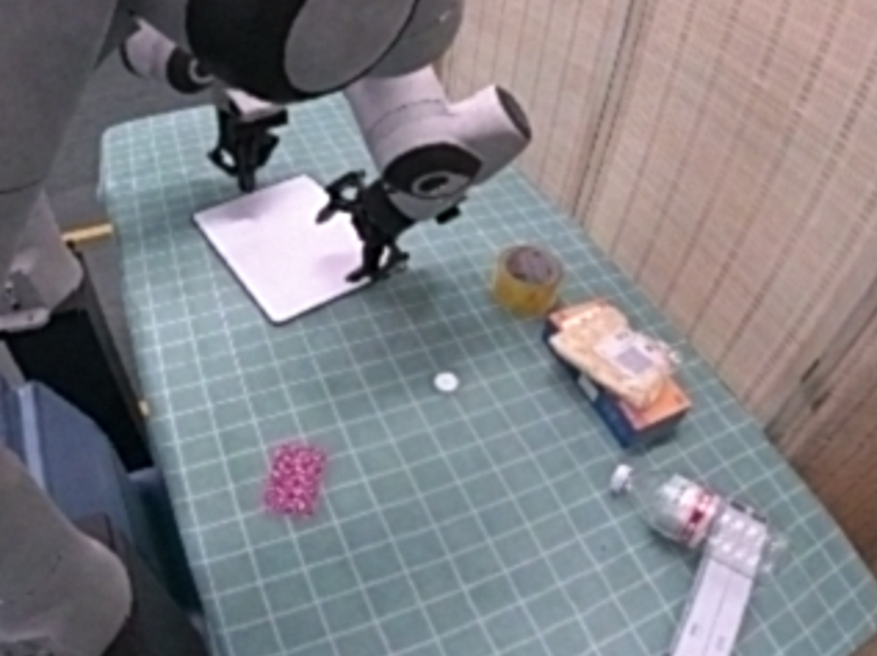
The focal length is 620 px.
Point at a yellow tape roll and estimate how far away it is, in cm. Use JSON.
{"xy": [549, 275], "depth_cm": 88.1}
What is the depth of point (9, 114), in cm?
18.0
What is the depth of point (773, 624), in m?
0.56
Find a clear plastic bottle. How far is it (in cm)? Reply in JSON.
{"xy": [704, 524], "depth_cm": 57.6}
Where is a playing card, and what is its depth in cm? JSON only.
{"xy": [302, 485], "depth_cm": 65.4}
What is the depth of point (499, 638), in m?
0.56
